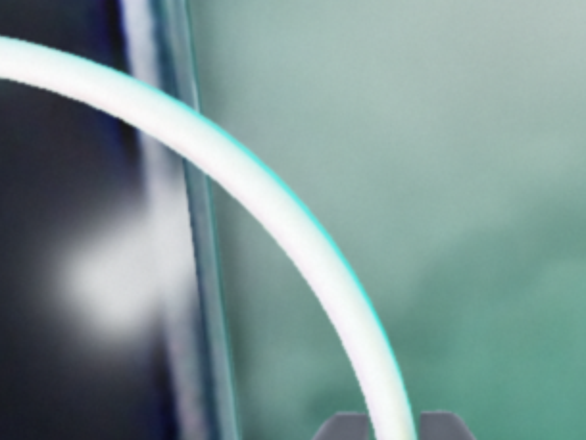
The spot at (462, 431) is how far from the camera? Tell me briefly. -> Close to 0.106 m.
How far is the spot at (118, 25) from where the picture was taken? Tell me briefly. -> Its depth is about 0.137 m.
Work out which of the spot at (202, 348) and the spot at (369, 314) is closer to the camera. Tell me briefly. -> It looks like the spot at (369, 314) is nearer.
distance camera the spot at (58, 8)
Tell me briefly. -> Somewhere near 0.138 m.
Depth estimate for the spot at (333, 289), please. Tell me briefly. -> Roughly 0.110 m from the viewpoint.
What is the Euclidean distance between the spot at (462, 431) and the spot at (369, 314)? Tell me briefly. -> I'd say 0.012 m.
